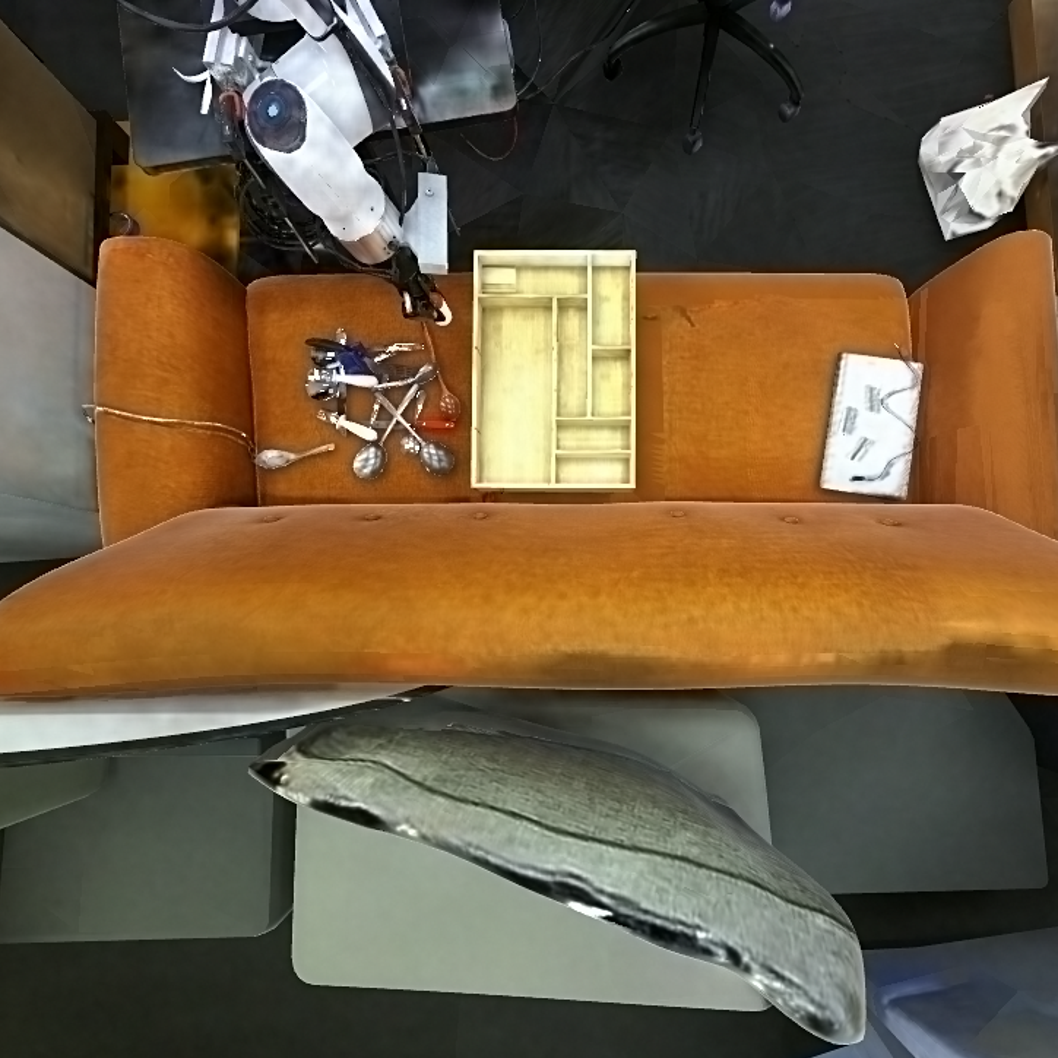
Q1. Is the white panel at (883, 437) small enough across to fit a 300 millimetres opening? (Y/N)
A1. Y

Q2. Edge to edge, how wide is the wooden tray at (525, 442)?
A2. 304 millimetres or so.

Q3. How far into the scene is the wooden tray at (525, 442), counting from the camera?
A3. It's 919 millimetres away.

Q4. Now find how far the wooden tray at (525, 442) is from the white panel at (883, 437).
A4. Approximately 764 millimetres.

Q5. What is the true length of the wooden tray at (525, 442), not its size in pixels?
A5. 461 millimetres or so.

